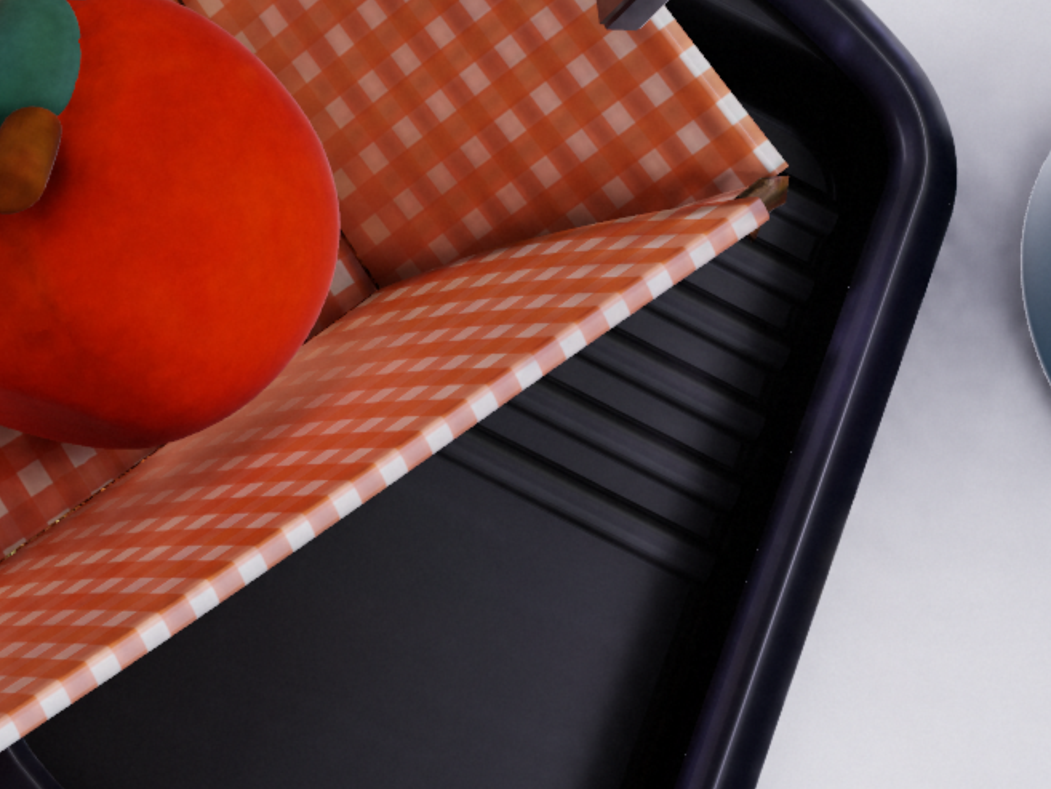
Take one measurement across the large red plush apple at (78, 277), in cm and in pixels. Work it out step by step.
Real size ~ 8.1 cm
Opposite edges: (26, 433), (171, 0)
Apparent size = sqrt((171 - 26)**2 + (433 - 0)**2) = 457 px
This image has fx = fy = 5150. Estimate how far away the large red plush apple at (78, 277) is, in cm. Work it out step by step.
Depth = focal length * real size / apparent size = 5150 * 8.1 / 457 = 91.3 cm
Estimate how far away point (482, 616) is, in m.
0.99
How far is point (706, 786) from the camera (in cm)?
95.8
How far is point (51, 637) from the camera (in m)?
0.85
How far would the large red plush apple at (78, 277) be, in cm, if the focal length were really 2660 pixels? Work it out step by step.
Depth = focal length * real size / apparent size = 2660 * 8.1 / 457 = 47.1 cm
